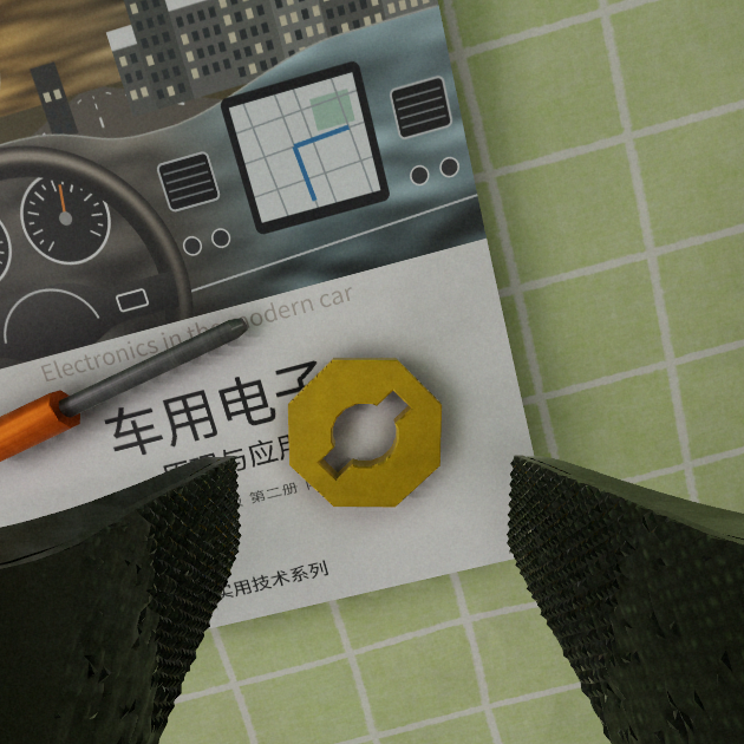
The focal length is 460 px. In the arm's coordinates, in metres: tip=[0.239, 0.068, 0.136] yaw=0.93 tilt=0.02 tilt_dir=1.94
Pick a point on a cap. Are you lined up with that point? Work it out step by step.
Cap: at (399, 467)
Going straight down, the gripper lands at: (365, 431)
Error right in the picture ≈ 0.009 m
Error up in the picture ≈ -0.009 m
Picture right, in the arm's axes = (cos(yaw), sin(yaw)) = (cos(0.93), sin(0.93)) = (0.598, 0.802)
Picture up, in the arm's axes = (-sin(yaw), cos(yaw)) = (-0.802, 0.598)
Move = error right * picture right + error up * picture up = 0.009 * (0.598, 0.802) + (-0.009) * (-0.802, 0.598) = (0.013, 0.002) m
New position = tip + move = (0.239, 0.068) + (0.013, 0.002) = (0.252, 0.070) m
Distance to move = sqrt(0.013^2 + 0.002^2) = 0.013 m
Lined up (within 0.02 m)? 0.013 < 0.02, so yes
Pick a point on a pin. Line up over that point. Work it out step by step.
Pin: at (14, 437)
Going straight down, the gripper lands at: (365, 431)
Error right in the picture ≈ -0.103 m
Error up in the picture ≈ 0.002 m
Picture right, in the arm's axes = (cos(yaw), sin(yaw)) = (cos(0.93), sin(0.93)) = (0.598, 0.802)
Picture up, in the arm's axes = (-sin(yaw), cos(yaw)) = (-0.802, 0.598)
Move = error right * picture right + error up * picture up = -0.103 * (0.598, 0.802) + 0.002 * (-0.802, 0.598) = (-0.063, -0.081) m
New position = tip + move = (0.239, 0.068) + (-0.063, -0.081) = (0.176, -0.013) m
Distance to move = sqrt((-0.063)^2 + (-0.081)^2) = 0.103 m
Lined up to begin with (within 0.02 m)? 0.103 >= 0.02, so no
